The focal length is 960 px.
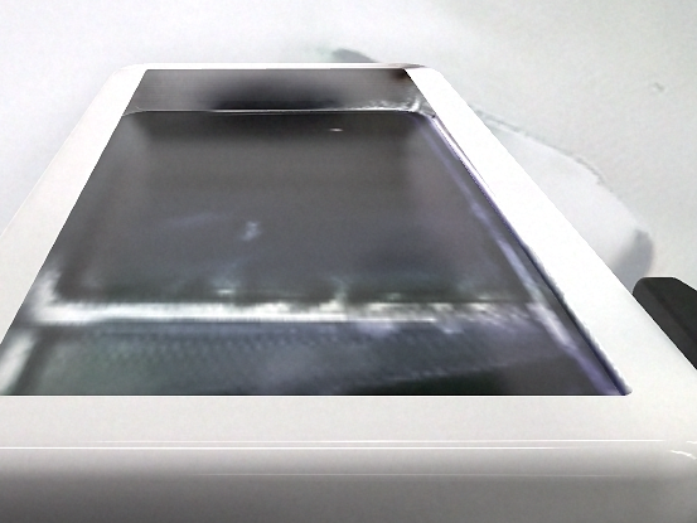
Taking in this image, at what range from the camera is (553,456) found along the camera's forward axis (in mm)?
83

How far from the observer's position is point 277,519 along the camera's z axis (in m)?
0.082

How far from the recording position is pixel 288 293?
0.137 meters

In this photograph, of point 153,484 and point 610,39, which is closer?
point 153,484

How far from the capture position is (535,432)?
8.4cm

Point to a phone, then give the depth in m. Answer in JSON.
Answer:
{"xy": [202, 405], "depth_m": 0.086}

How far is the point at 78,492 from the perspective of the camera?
80 mm

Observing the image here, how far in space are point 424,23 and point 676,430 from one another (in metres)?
0.191

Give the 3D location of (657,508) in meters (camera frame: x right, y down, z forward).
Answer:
(0.026, 0.021, 0.085)

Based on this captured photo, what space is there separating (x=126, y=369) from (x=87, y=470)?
0.036m

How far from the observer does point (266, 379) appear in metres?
0.114

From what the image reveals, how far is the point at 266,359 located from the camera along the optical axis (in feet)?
0.388

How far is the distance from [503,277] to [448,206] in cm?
3.2

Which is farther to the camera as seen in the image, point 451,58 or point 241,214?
point 451,58

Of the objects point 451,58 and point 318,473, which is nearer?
point 318,473

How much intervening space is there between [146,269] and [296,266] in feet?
0.075

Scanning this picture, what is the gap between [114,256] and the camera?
0.147 meters

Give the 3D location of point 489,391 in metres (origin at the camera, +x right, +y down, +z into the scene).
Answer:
(0.016, 0.015, 0.114)
